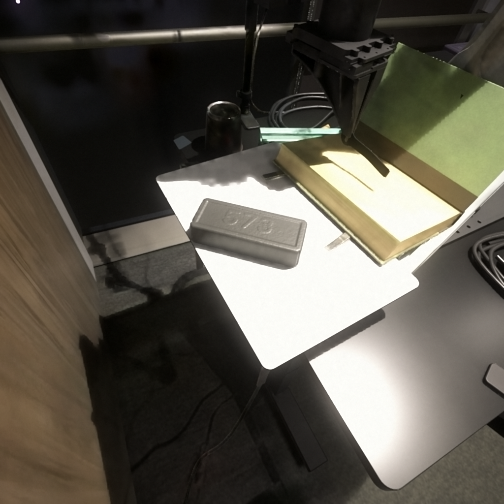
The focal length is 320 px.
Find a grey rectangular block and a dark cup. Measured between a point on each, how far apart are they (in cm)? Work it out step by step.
Grey rectangular block: pixel (289, 233), depth: about 35.1 cm
Dark cup: pixel (218, 143), depth: about 54.4 cm
Offset in the image plane: about 19.0 cm
Depth offset = 54.4 - 35.1 = 19.3 cm
Total distance = sqrt(offset in the image plane^2 + depth offset^2) = sqrt(19.0^2 + 19.3^2) = 27.1 cm
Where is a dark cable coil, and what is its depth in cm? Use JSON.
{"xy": [495, 274], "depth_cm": 43.3}
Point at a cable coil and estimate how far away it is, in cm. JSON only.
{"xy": [271, 112], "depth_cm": 65.1}
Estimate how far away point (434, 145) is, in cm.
41.9
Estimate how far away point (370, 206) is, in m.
0.376
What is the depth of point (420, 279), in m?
0.432
